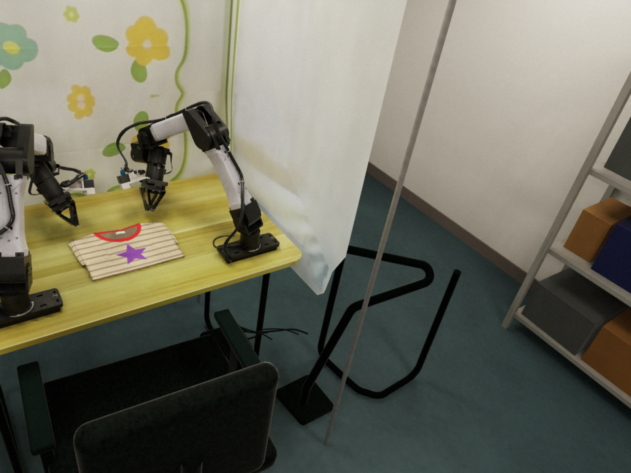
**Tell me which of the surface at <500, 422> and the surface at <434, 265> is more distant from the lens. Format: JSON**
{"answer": "surface at <434, 265>"}

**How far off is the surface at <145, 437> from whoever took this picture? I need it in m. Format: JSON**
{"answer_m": 0.9}

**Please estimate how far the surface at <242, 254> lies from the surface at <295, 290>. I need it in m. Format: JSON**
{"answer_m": 1.1}

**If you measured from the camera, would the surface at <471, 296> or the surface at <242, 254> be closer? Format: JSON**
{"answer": "surface at <242, 254>"}

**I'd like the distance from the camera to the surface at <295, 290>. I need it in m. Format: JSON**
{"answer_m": 2.6}

